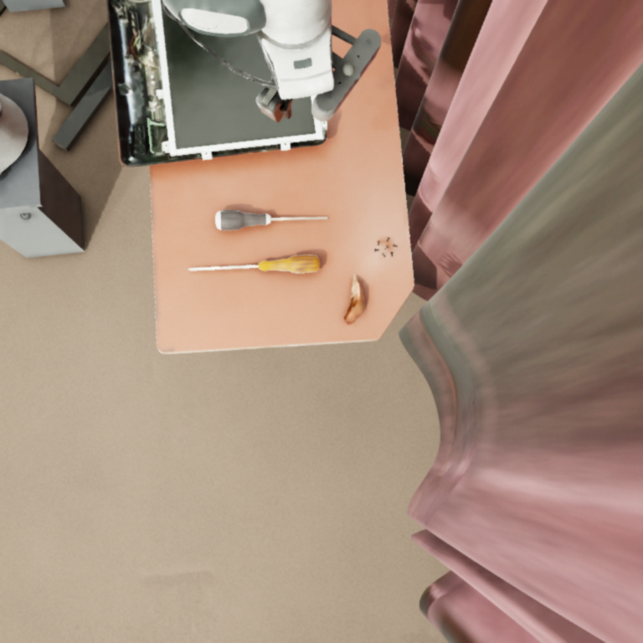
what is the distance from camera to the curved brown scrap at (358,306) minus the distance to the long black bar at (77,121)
-54 cm
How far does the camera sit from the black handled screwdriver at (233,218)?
128 cm
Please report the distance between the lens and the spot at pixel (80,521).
168 cm
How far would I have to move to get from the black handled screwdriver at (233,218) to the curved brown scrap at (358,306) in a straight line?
25 cm
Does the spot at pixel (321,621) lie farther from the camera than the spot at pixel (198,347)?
yep
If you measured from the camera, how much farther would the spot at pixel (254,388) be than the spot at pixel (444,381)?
31 cm
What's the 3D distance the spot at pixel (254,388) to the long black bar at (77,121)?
75 cm
